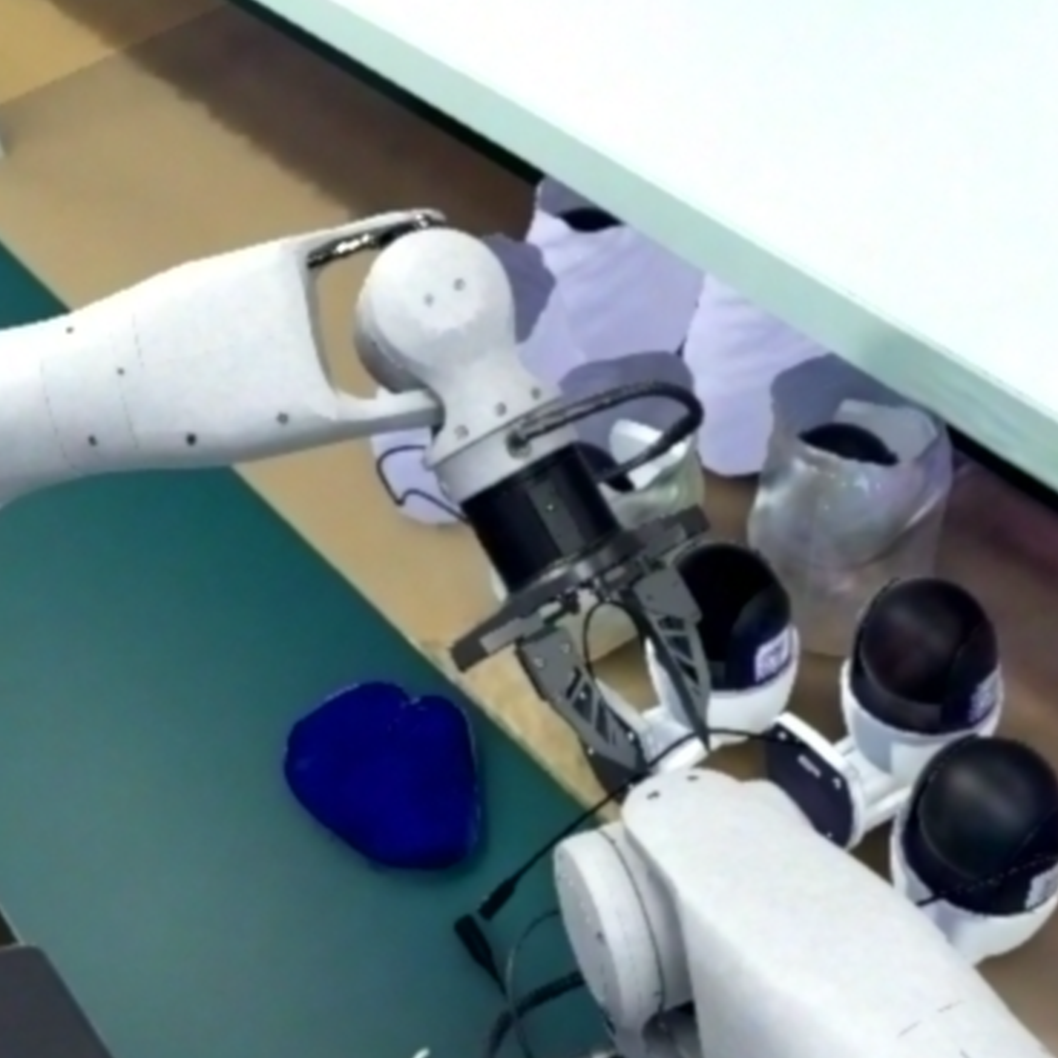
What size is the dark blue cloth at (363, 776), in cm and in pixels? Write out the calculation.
True span ≈ 14.7 cm
Endpoints: (285, 776), (476, 776)
Span in the image = 476 - 285 = 191 px
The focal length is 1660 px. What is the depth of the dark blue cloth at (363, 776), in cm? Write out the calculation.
Distance = focal length * true span / span in the image = 1660 * 14.7 / 191 = 127.8 cm
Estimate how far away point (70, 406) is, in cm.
81.9
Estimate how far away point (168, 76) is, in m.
2.153
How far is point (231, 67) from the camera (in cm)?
215.0
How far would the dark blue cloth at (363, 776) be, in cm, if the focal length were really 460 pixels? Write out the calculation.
Distance = focal length * true span / span in the image = 460 * 14.7 / 191 = 35.4 cm
